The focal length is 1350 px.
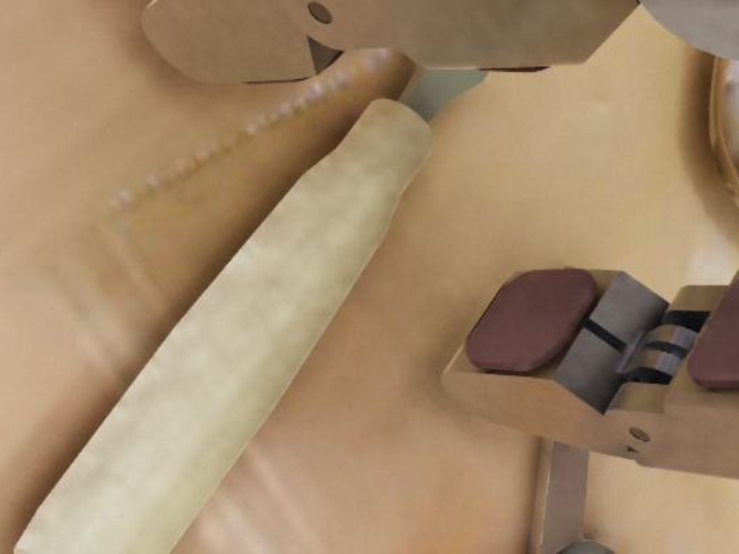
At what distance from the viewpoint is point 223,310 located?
286mm

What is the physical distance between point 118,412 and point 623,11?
14.0 centimetres

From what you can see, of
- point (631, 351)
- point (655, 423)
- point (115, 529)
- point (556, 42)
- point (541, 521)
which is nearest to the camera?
point (556, 42)

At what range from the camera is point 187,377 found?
278mm

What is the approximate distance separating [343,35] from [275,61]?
2.7 cm

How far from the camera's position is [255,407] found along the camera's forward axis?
11.18 inches

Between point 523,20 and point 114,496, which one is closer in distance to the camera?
point 523,20

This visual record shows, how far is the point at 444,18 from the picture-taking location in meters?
0.215

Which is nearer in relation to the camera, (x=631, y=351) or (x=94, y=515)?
(x=94, y=515)

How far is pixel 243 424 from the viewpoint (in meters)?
0.282

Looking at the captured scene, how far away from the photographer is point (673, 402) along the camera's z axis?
27.2 centimetres

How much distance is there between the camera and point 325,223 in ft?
0.980

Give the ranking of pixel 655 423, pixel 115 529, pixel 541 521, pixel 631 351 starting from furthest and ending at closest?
pixel 541 521
pixel 631 351
pixel 655 423
pixel 115 529

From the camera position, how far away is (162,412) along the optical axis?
10.81 inches

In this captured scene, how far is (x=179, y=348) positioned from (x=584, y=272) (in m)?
0.097

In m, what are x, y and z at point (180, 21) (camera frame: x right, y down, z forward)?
(-0.037, -0.051, 0.267)

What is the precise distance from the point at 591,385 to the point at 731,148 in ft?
0.415

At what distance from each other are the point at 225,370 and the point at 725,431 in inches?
4.02

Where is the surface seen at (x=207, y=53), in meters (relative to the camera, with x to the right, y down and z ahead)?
(-0.033, -0.045, 0.272)

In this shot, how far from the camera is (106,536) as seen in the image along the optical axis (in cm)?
26.3

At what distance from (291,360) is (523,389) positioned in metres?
0.057

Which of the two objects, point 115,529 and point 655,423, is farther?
point 655,423

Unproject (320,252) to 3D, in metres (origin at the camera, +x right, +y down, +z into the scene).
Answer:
(-0.011, -0.005, 0.296)
